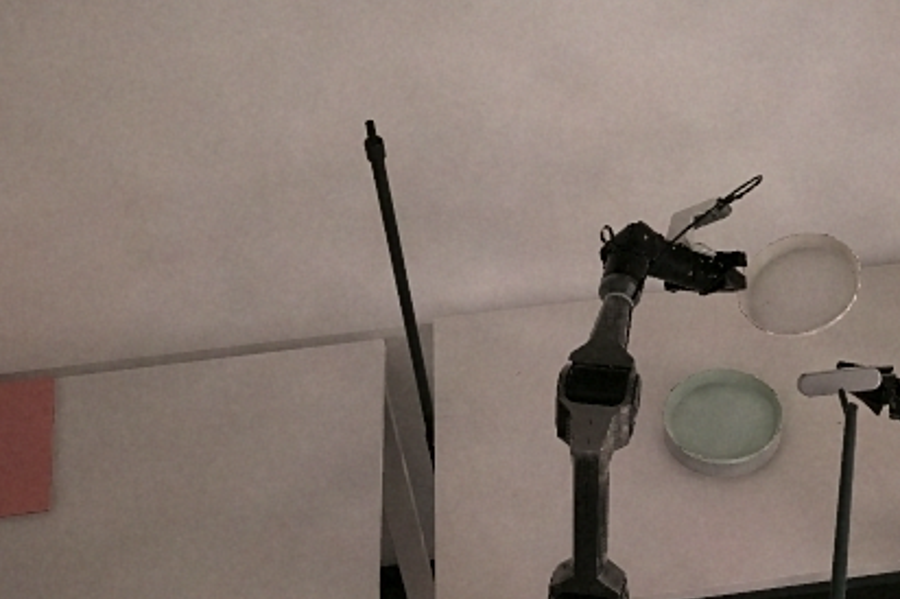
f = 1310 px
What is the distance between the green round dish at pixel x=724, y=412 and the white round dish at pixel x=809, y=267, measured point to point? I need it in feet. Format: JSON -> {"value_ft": 1}
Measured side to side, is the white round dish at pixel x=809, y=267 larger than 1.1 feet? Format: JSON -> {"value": false}
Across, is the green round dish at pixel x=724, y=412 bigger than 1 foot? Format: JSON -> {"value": false}
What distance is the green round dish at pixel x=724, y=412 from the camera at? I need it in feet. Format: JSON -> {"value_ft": 7}
